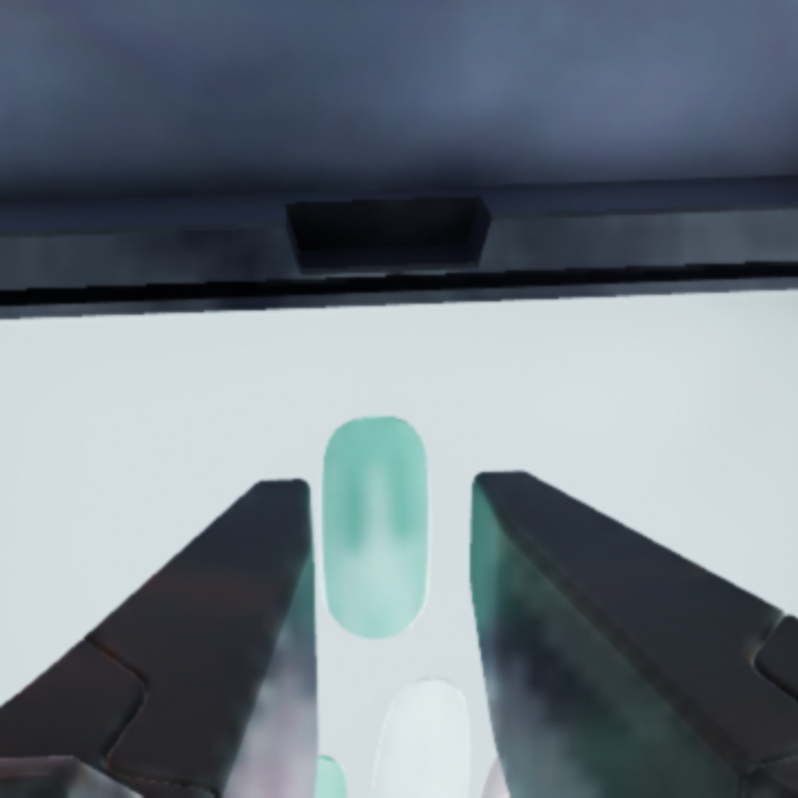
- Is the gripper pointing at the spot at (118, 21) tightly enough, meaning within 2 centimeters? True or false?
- false
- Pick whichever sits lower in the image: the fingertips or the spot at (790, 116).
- The fingertips are lower in the image.
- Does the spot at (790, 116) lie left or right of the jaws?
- Right, judging by the image.
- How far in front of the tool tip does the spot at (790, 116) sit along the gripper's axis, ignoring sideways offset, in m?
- About 0.015 meters, forward only.
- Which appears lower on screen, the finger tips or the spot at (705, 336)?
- The finger tips are lower in the image.
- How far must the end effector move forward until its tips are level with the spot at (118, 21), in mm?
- 14 millimeters from the fingertips.
